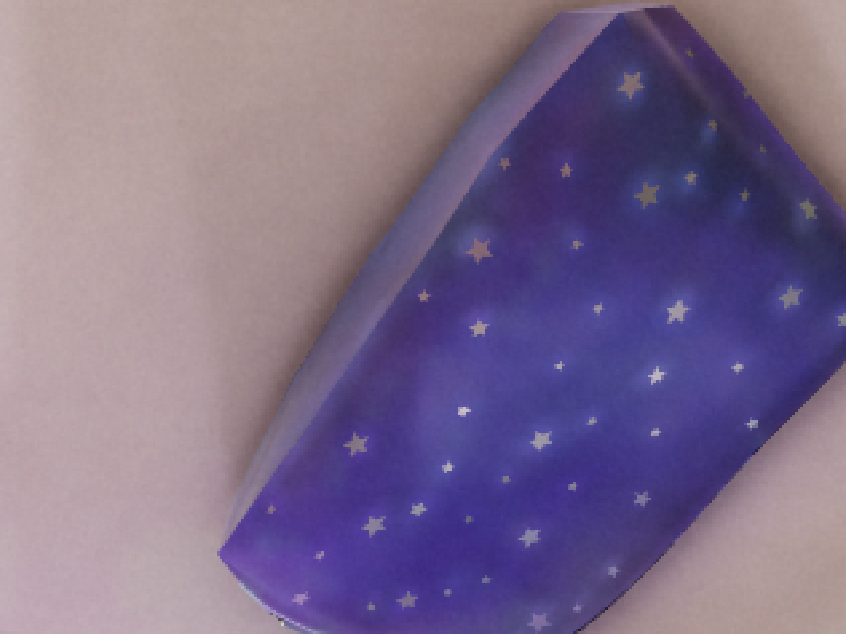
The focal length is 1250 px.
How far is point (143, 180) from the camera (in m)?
0.38
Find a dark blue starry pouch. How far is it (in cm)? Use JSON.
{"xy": [467, 383], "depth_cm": 32.6}
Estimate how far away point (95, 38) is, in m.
0.37
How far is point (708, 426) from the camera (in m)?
0.35
